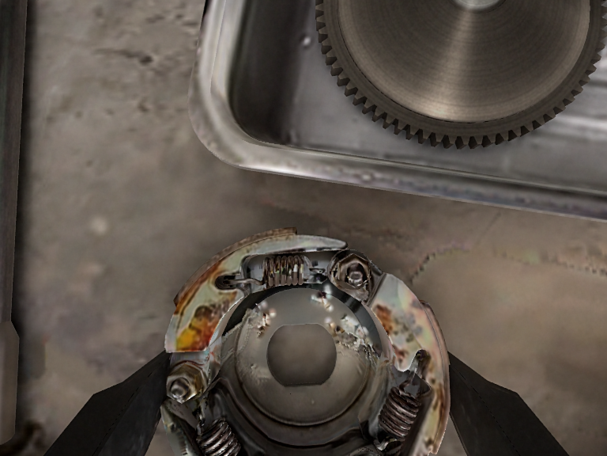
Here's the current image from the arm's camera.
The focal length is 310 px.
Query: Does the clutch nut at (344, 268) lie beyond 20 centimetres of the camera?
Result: no
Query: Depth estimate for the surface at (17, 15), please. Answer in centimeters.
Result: 13.7
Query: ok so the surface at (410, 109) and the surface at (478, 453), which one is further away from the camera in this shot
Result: surface at (410, 109)
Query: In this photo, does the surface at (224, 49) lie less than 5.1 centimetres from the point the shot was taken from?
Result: no
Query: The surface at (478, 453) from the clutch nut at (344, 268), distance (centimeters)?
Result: 6.2
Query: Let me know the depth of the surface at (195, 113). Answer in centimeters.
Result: 9.6
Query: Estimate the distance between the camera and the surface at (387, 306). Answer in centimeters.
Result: 10.4
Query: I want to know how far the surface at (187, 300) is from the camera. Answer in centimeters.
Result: 10.3
